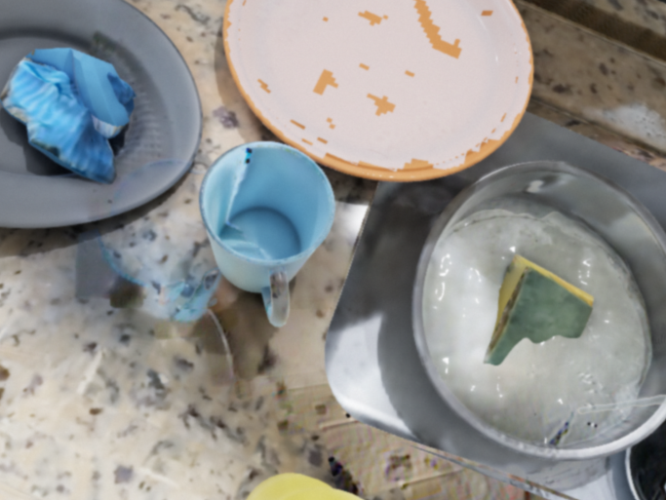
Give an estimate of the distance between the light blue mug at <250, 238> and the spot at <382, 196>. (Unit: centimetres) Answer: 23.1 centimetres
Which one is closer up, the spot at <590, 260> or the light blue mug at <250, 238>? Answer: The light blue mug at <250, 238>
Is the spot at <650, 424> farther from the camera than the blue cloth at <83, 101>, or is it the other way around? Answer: The spot at <650, 424>
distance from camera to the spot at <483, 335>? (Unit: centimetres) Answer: 51.9 centimetres
